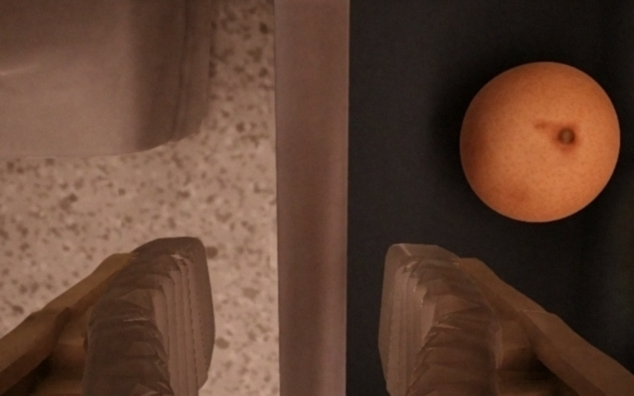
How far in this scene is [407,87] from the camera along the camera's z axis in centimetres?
27.9

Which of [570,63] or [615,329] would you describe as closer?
[570,63]

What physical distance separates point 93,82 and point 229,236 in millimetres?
358

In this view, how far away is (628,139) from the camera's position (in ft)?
0.937

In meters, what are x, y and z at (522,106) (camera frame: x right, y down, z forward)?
(0.069, -0.031, 0.233)

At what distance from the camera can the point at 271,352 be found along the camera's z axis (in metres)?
0.977

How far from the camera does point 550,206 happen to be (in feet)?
0.785

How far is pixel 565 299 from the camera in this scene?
11.95 inches

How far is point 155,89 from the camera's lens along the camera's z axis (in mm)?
670

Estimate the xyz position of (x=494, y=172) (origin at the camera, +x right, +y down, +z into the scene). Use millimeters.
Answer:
(62, -9, 239)

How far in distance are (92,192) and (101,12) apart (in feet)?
1.297

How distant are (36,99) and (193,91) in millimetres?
196

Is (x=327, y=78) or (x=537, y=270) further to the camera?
(x=537, y=270)

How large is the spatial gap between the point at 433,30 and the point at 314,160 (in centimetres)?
13.0

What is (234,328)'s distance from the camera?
0.968 m

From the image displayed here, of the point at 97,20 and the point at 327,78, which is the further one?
the point at 97,20

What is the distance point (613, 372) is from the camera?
0.261 ft

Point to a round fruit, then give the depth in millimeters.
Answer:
(549, 115), 229 millimeters
